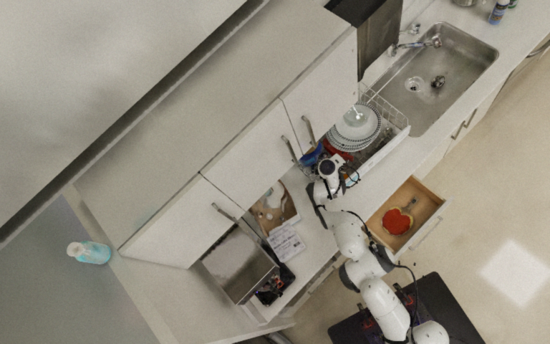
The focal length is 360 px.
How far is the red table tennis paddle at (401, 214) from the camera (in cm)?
195.2
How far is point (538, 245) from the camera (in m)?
2.390
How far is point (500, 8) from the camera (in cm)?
194.9
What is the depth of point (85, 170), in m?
1.207
